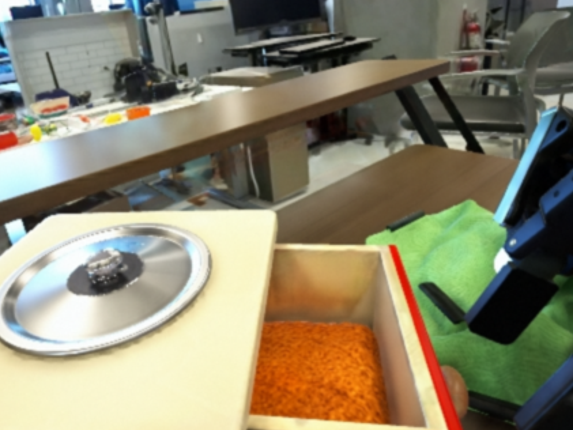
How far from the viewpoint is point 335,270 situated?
0.240 metres

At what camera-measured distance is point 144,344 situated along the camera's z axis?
6.11 inches

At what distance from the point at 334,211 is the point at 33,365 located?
1.227 feet

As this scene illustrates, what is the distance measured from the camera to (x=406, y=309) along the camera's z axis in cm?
19.0

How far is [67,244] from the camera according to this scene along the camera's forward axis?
21.6cm

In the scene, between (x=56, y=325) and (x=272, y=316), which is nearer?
(x=56, y=325)

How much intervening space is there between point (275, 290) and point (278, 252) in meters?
0.027

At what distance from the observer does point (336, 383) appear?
7.87 inches

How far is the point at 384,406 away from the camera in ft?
0.656

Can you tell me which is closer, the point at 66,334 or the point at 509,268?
the point at 66,334

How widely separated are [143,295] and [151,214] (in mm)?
85

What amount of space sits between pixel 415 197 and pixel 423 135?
20.7 cm

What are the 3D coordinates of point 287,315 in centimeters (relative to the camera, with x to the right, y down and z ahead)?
(0.0, 5.9, 25.7)

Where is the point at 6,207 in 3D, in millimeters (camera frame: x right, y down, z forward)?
(-179, -5, 251)

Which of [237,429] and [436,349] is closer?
[237,429]

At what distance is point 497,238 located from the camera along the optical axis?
1.199 feet

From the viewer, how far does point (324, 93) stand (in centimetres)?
46.3
